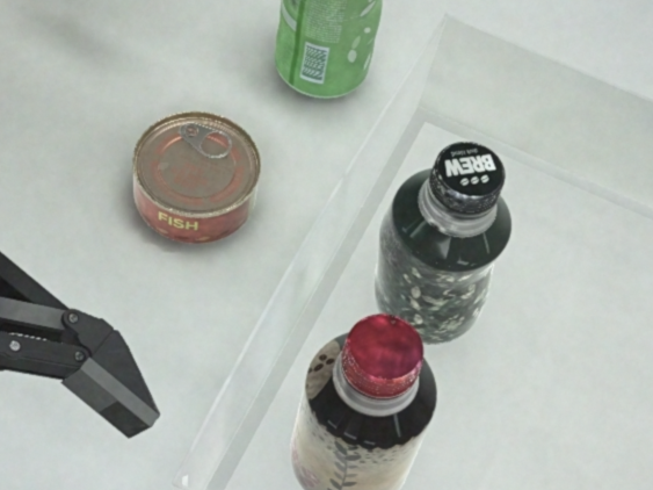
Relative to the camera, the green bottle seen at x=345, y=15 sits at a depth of 80 cm.
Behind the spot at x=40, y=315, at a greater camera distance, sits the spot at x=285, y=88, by 34 cm.
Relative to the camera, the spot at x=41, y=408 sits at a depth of 73 cm.
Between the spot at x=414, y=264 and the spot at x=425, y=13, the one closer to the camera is the spot at x=414, y=264.
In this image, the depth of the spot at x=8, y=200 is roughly 80 cm.
